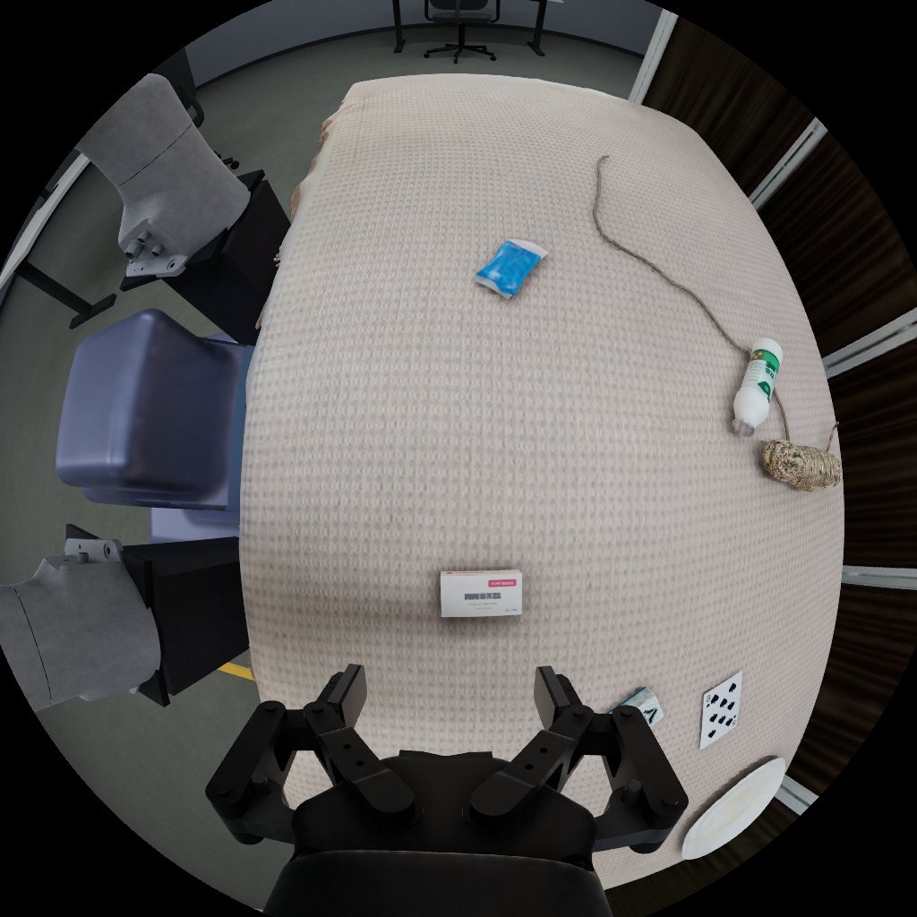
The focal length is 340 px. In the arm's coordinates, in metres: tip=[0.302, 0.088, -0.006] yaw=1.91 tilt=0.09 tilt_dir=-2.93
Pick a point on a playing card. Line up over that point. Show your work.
Playing card: pixel (714, 720)
Where the gripper would land: (451, 626)
Gap right in the picture ≈ 0.272 m
Gap up in the picture ≈ -0.152 m
Picture right, in the arm's axes = (cos(yaw), sin(yaw)) = (cos(1.91), sin(1.91)) = (-0.333, 0.943)
Picture up, in the arm's axes = (-sin(yaw), cos(yaw)) = (-0.943, -0.333)
Move = gap right × picture right + gap up × picture up = 0.272 × (-0.333, 0.943) + (-0.152) × (-0.943, -0.333) = (0.053, 0.307) m
Target = tip + move = (0.302, 0.088) + (0.053, 0.307) = (0.355, 0.395) m
Distance to move = √(0.053² + 0.307²) = 0.312 m
Lined up before the move (within 0.02 m)? 0.312 ≥ 0.02, so no
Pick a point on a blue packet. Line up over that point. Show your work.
Blue packet: pixel (509, 277)
Where the gripper would land: (451, 626)
Gap right in the picture ≈ 0.048 m
Gap up in the picture ≈ 0.275 m
Picture right, in the arm's axes = (cos(yaw), sin(yaw)) = (cos(1.91), sin(1.91)) = (-0.333, 0.943)
Picture up, in the arm's axes = (-sin(yaw), cos(yaw)) = (-0.943, -0.333)
Move = gap right × picture right + gap up × picture up = 0.048 × (-0.333, 0.943) + 0.275 × (-0.943, -0.333) = (-0.275, -0.046) m
Target = tip + move = (0.302, 0.088) + (-0.275, -0.046) = (0.027, 0.042) m
Distance to move = √((-0.275)² + (-0.046)²) = 0.279 m
Lined up before the move (within 0.02 m)? 0.279 ≥ 0.02, so no
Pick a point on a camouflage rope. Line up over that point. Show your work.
Camouflage rope: pixel (809, 465)
Where the gripper would land: (451, 626)
Gap right in the picture ≈ 0.357 m
Gap up in the picture ≈ 0.113 m
Picture right, in the arm's axes = (cos(yaw), sin(yaw)) = (cos(1.91), sin(1.91)) = (-0.333, 0.943)
Picture up, in the arm's axes = (-sin(yaw), cos(yaw)) = (-0.943, -0.333)
Move = gap right × picture right + gap up × picture up = 0.357 × (-0.333, 0.943) + 0.113 × (-0.943, -0.333) = (-0.225, 0.299) m
Target = tip + move = (0.302, 0.088) + (-0.225, 0.299) = (0.077, 0.387) m
Distance to move = √((-0.225)² + 0.299²) = 0.374 m
Lined up before the move (within 0.02 m)? 0.374 ≥ 0.02, so no
